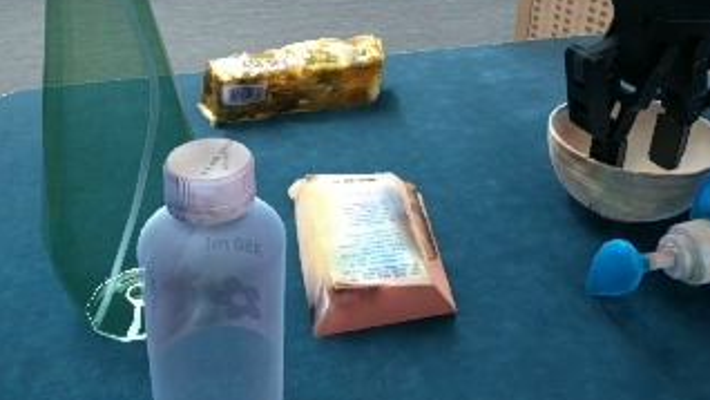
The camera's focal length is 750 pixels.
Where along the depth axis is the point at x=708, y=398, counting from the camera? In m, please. 0.408 meters.
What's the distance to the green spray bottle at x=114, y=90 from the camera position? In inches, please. About 13.8 inches.
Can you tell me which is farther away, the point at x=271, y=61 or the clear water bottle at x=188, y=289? Farther: the point at x=271, y=61
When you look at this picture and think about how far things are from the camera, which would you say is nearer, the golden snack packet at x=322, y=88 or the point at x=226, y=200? Should be the point at x=226, y=200.
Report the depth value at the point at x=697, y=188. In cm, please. Somewhere near 49.4 centimeters.
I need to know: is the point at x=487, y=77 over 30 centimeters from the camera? Yes
